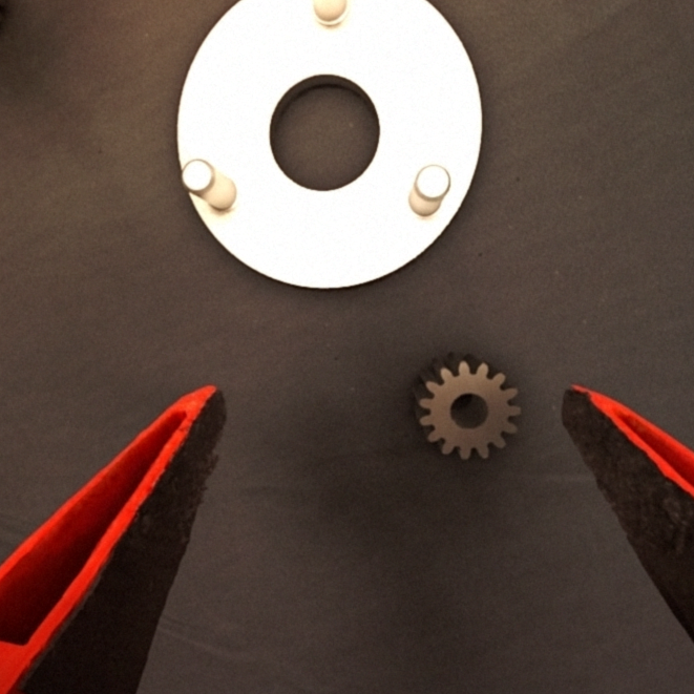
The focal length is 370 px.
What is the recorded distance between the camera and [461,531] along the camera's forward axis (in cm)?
19.1

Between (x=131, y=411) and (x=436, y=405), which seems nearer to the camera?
(x=436, y=405)

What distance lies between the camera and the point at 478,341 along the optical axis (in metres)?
0.177

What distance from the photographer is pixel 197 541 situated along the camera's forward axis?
0.669ft

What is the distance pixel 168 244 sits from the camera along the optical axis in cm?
18.1

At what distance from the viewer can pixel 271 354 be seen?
0.185 metres

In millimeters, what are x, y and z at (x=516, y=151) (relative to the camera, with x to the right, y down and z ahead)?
(76, -89, 163)

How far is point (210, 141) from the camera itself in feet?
0.540

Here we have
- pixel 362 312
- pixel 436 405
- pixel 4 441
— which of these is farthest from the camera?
pixel 4 441

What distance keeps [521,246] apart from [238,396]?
15.5cm

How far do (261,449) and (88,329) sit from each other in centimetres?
11.1

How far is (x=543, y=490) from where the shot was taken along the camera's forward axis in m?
0.185

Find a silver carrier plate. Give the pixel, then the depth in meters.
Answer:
[278, 58], 0.157 meters

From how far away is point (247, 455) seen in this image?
194 millimetres

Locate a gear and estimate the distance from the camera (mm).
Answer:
(488, 379), 153 mm

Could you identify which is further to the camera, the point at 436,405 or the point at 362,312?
the point at 362,312

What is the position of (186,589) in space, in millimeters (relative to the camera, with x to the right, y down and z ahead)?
(-89, 132, 209)

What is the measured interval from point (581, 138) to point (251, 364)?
0.609 feet

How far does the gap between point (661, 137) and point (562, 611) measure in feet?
0.750
